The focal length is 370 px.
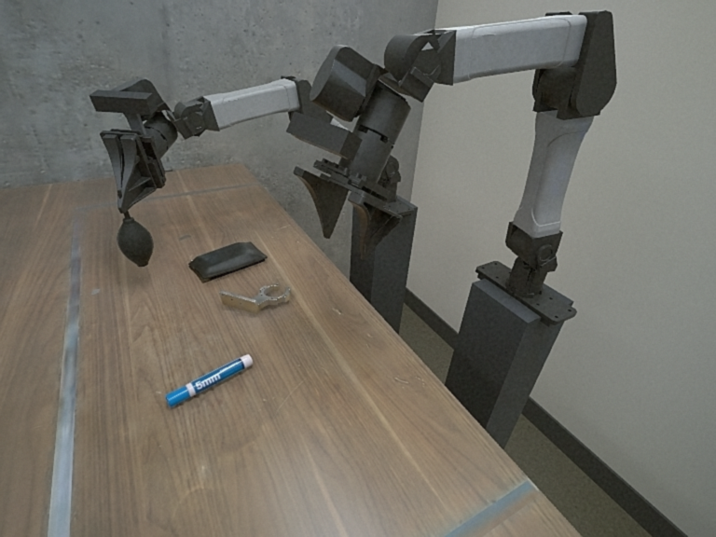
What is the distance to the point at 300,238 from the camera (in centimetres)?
88.6

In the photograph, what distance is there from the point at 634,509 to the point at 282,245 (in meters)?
1.405

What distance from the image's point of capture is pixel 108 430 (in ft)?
1.485

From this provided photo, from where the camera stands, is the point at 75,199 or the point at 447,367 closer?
the point at 75,199

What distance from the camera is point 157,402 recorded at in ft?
1.604

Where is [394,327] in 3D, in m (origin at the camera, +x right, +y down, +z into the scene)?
(0.133, 0.214, 1.328)

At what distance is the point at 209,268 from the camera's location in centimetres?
72.4

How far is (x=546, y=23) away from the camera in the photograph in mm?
447

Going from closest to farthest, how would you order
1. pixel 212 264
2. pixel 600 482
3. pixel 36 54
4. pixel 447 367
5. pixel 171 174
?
pixel 212 264 → pixel 36 54 → pixel 171 174 → pixel 600 482 → pixel 447 367

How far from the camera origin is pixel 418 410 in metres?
0.499

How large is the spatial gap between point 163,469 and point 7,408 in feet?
0.783

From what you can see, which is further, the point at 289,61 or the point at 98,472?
the point at 289,61

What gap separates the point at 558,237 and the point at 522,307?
0.485 ft

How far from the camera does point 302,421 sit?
1.561 ft

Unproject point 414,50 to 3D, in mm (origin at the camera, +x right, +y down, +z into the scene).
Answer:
(63, -243, 411)

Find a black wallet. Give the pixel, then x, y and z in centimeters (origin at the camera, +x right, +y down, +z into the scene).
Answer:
(215,269), at (-28.1, 0.3, 72.6)

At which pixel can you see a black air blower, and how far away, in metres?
(130, 234), 0.625 metres

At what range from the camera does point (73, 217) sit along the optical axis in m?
0.915

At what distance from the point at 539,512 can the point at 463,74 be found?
1.659ft
